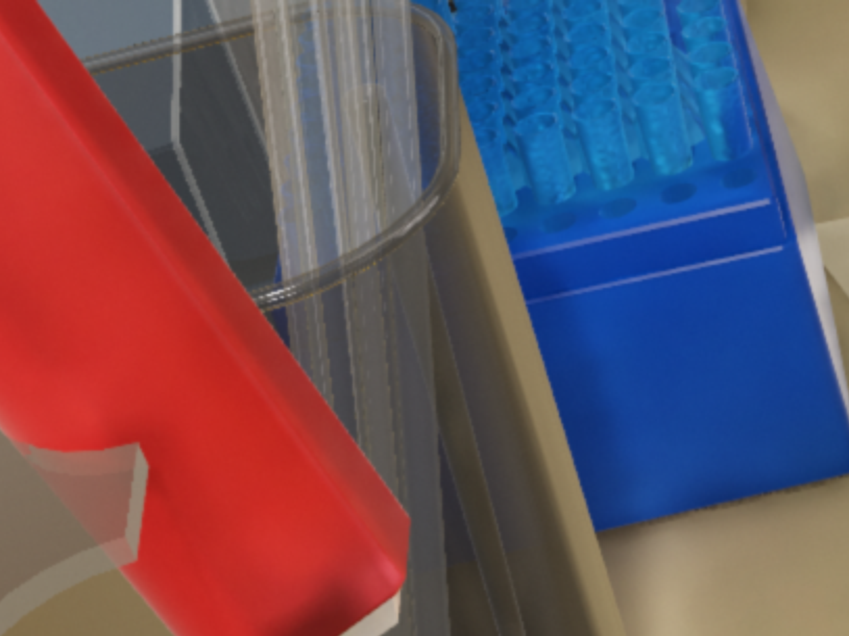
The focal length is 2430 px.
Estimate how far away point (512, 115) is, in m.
0.500
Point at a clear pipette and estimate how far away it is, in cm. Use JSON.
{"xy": [299, 34], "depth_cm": 39.5}
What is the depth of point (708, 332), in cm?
47.0
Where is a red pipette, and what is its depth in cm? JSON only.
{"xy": [30, 255], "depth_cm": 23.5}
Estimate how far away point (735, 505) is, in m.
0.495
